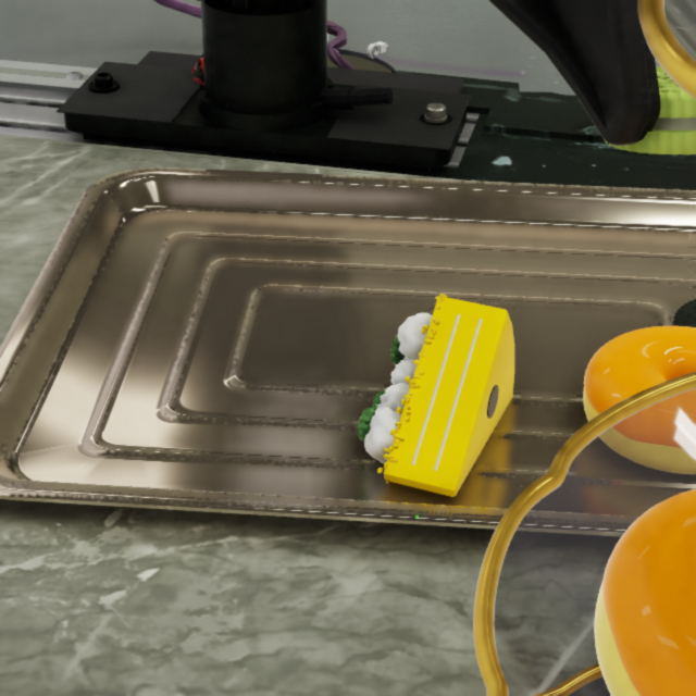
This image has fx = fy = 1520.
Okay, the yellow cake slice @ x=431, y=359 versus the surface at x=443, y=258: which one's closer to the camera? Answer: yellow cake slice @ x=431, y=359
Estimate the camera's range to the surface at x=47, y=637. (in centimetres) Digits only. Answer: 45.7
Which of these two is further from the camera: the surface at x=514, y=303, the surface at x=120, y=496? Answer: surface at x=514, y=303
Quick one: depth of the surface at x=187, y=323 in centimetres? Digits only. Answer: 60.9
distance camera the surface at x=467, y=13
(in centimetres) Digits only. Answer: 93.2
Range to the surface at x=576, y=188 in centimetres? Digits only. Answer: 69.0
